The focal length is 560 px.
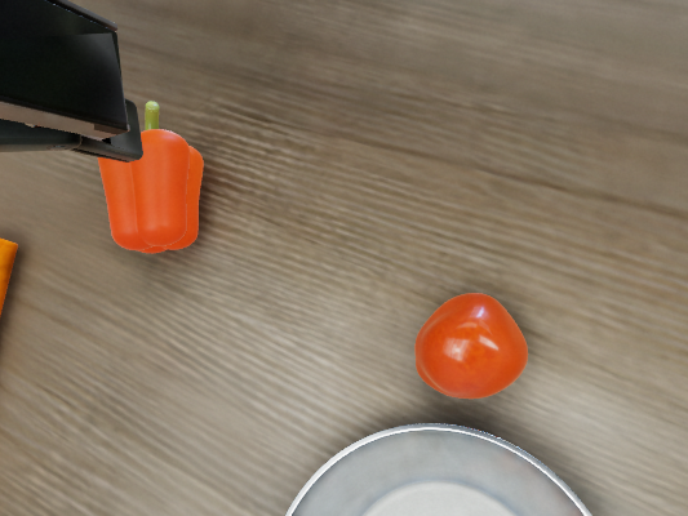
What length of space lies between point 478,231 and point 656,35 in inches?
4.86

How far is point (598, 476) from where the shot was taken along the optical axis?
8.72 inches

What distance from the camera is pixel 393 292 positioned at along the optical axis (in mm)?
264

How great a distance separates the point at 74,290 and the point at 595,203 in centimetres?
27.3

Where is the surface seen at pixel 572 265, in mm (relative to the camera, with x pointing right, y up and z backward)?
(100, -3, -243)

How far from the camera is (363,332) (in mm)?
263

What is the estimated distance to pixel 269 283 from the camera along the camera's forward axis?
0.283 metres

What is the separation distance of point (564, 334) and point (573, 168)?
0.250 ft

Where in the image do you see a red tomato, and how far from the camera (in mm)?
[449, 354], 210 mm

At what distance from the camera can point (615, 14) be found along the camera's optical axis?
265 mm

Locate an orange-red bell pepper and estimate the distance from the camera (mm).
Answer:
(146,213), 269 mm

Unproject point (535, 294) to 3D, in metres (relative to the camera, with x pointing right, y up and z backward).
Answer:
(0.084, -0.016, -0.245)

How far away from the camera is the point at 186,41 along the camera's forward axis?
0.336 metres

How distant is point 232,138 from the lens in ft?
1.017

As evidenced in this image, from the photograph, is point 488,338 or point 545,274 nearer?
point 488,338

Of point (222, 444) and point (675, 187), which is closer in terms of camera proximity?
point (675, 187)

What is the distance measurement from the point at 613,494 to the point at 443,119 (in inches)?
7.16

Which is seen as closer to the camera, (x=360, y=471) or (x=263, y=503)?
(x=360, y=471)

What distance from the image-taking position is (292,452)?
0.851ft
